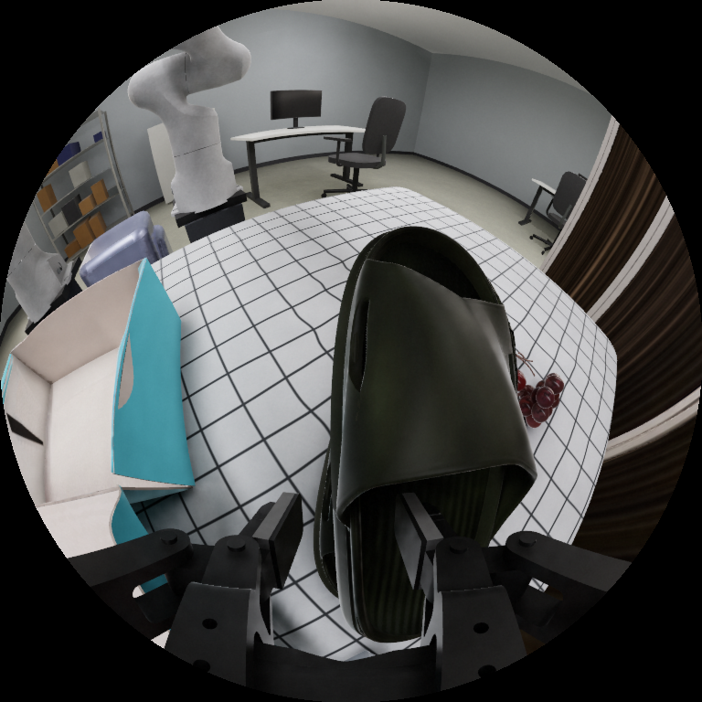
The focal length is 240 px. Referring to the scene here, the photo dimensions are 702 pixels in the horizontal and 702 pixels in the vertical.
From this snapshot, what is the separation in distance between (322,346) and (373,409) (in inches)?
6.41

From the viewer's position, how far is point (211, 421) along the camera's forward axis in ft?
0.606

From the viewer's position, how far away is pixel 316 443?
0.608ft

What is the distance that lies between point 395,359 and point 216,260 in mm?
345

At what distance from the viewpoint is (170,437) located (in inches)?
5.63

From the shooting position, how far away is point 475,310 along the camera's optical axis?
0.366 feet

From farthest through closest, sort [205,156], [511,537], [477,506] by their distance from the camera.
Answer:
[205,156]
[477,506]
[511,537]

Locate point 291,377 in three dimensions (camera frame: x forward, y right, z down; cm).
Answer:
(21.7, -5.5, 2.4)

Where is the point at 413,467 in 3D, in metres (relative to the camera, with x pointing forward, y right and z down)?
(0.064, 0.018, 0.034)

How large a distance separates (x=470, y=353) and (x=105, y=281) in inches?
12.23

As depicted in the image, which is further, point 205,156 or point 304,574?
point 205,156

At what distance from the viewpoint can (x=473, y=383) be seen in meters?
0.077

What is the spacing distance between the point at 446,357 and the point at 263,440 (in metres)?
0.163

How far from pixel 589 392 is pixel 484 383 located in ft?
1.111

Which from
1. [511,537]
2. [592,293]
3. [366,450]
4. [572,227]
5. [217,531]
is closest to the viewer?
[511,537]

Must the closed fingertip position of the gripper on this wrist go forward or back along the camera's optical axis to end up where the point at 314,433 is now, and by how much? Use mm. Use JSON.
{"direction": "forward", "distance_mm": 111}

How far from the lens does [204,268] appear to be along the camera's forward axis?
0.988ft

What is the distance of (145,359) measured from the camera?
0.136 metres

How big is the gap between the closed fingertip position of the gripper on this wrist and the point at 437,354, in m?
0.073

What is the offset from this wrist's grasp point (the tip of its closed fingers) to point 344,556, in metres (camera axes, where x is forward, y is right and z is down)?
(0.012, -0.002, 0.037)

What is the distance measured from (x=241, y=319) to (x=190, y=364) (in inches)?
2.99

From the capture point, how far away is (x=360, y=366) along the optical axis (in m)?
0.104

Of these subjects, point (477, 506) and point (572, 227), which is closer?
point (477, 506)

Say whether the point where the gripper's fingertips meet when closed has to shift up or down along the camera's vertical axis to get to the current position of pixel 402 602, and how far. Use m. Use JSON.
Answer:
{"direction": "down", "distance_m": 0.082}

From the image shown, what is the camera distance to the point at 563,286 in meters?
0.678

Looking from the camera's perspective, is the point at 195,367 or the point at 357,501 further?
the point at 195,367

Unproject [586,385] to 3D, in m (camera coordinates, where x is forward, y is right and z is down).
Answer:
(0.235, 0.348, 0.051)
